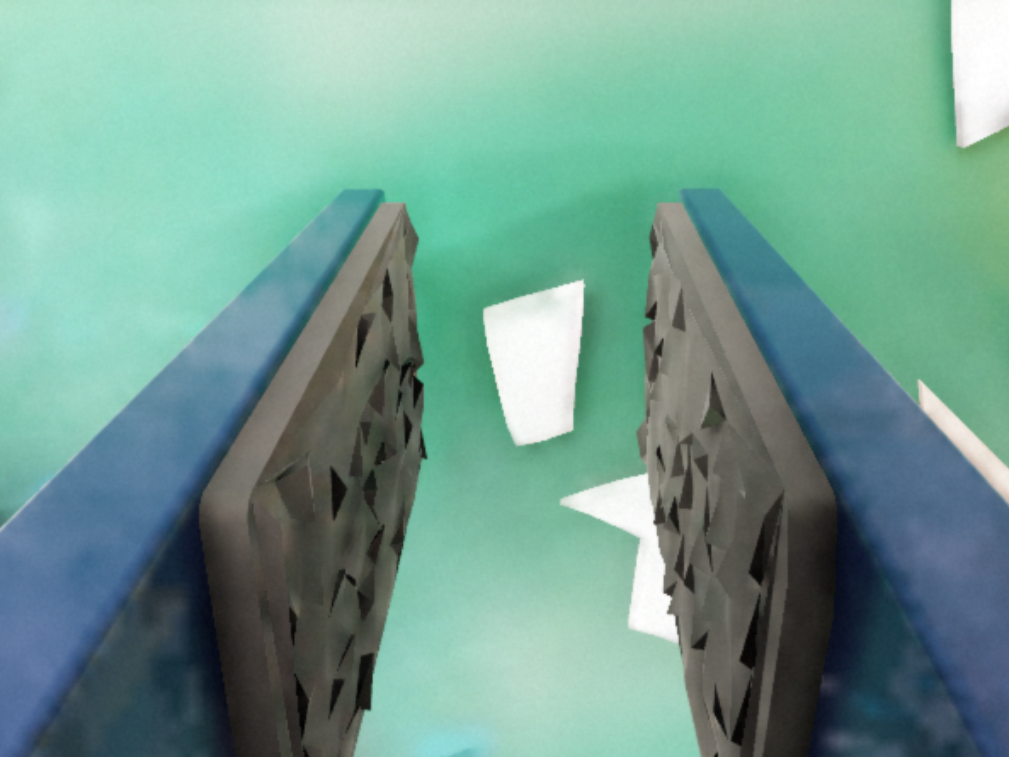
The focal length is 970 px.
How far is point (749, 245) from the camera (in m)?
0.068
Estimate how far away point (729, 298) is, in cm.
6.1
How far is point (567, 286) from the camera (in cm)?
9.8
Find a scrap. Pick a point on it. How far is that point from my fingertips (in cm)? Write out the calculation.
Where the fingertips would meet: at (533, 335), depth ≈ 9.0 cm
Scrap: at (536, 337), depth ≈ 10.0 cm
Ahead = object depth - fingertip depth = 10.0 - 9.0 = 1.0 cm
Right of the fingertips ≈ 0.0 cm
Down from the fingertips ≈ -0.1 cm
Distance = √(ahead² + right² + down²) = √(1.0² + 0.0² + (-0.1)²) = 1.0 cm
